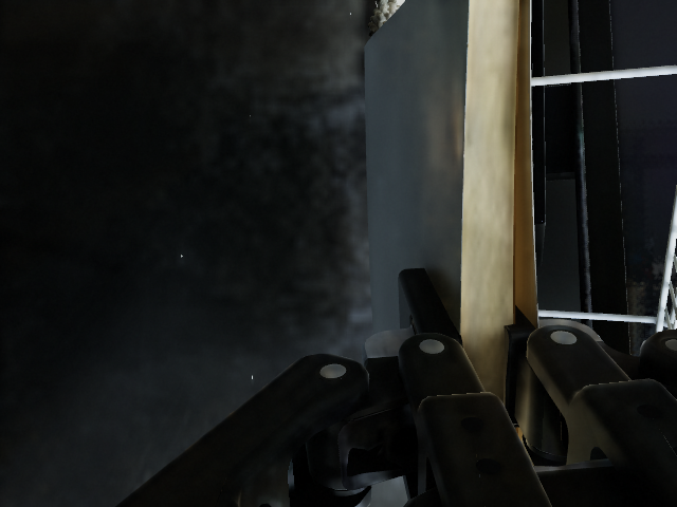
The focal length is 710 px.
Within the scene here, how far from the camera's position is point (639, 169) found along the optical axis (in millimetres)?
1095

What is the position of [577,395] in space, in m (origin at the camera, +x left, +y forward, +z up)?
(-0.036, 0.106, -0.021)

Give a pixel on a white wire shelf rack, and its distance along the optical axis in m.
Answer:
[661,322], 0.577 m

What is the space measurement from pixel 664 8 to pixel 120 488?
124.7 centimetres

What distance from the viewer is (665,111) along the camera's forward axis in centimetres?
110.9

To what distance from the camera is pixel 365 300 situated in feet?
1.208

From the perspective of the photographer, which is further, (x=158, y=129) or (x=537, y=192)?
(x=537, y=192)

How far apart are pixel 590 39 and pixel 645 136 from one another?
193 millimetres

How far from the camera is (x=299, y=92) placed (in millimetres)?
263

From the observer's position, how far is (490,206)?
132 millimetres

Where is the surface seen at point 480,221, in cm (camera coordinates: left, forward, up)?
(-2.7, 13.3, 0.6)

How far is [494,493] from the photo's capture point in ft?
0.270

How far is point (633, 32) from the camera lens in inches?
45.71

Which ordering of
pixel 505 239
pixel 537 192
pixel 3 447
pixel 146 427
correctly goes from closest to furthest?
pixel 3 447
pixel 505 239
pixel 146 427
pixel 537 192

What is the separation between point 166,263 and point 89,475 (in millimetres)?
50

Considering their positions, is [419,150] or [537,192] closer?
[419,150]

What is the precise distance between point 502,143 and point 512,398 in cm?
4.9

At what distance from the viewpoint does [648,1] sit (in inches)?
45.98
